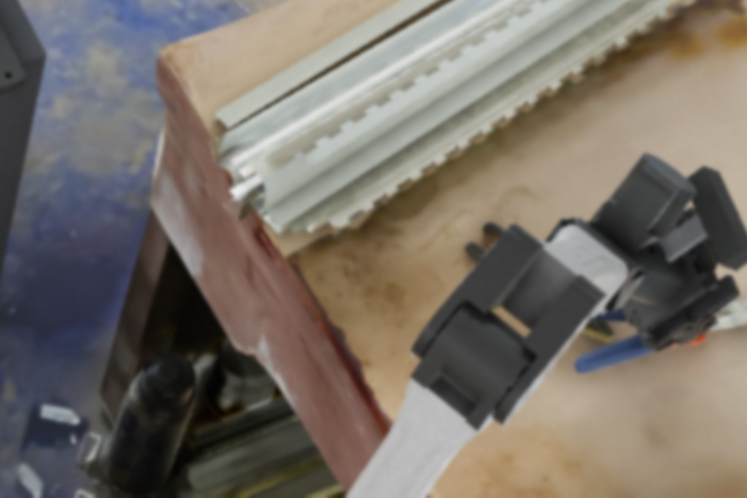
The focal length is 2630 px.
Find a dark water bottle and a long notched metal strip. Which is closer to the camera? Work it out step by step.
Dark water bottle: pixel (134, 475), depth ≈ 297.6 cm
Long notched metal strip: pixel (486, 72), depth ≈ 253.7 cm
Comparison: 253.7 < 297.6
Closer to the camera: long notched metal strip
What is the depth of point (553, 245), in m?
2.061
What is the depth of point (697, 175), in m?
2.311
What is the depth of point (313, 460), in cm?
305.9
